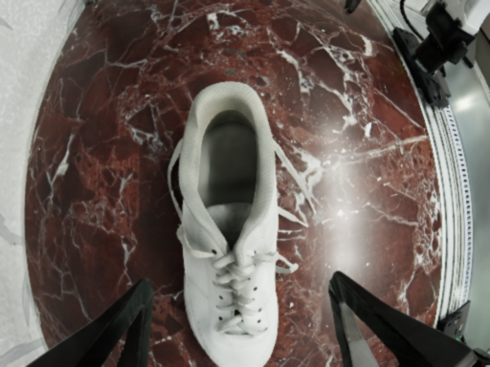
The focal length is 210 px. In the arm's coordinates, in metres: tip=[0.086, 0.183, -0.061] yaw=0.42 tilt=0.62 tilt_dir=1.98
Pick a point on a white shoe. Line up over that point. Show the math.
White shoe: at (235, 212)
Where the gripper would land: (238, 274)
Error right in the picture ≈ 0.000 m
Error up in the picture ≈ 0.041 m
Picture right, in the arm's axes = (cos(yaw), sin(yaw)) = (cos(0.42), sin(0.42)) = (0.913, 0.408)
Picture up, in the arm's axes = (-sin(yaw), cos(yaw)) = (-0.408, 0.913)
Move = error right × picture right + error up × picture up = 0.000 × (0.913, 0.408) + 0.041 × (-0.408, 0.913) = (-0.017, 0.037) m
Goal = tip + move = (0.086, 0.183) + (-0.017, 0.037) = (0.069, 0.220) m
Distance to move = √((-0.017)² + 0.037²) = 0.041 m
Lined up to begin with (within 0.02 m)? 0.041 ≥ 0.02, so no
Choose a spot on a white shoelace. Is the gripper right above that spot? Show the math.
White shoelace: at (294, 171)
Where the gripper would land: (238, 274)
Error right in the picture ≈ 0.071 m
Error up in the picture ≈ 0.088 m
Picture right, in the arm's axes = (cos(yaw), sin(yaw)) = (cos(0.42), sin(0.42)) = (0.913, 0.408)
Picture up, in the arm's axes = (-sin(yaw), cos(yaw)) = (-0.408, 0.913)
Move = error right × picture right + error up × picture up = 0.071 × (0.913, 0.408) + 0.088 × (-0.408, 0.913) = (0.029, 0.109) m
Goal = tip + move = (0.086, 0.183) + (0.029, 0.109) = (0.115, 0.292) m
Distance to move = √(0.029² + 0.109²) = 0.113 m
Lined up (within 0.02 m)? 0.113 ≥ 0.02, so no
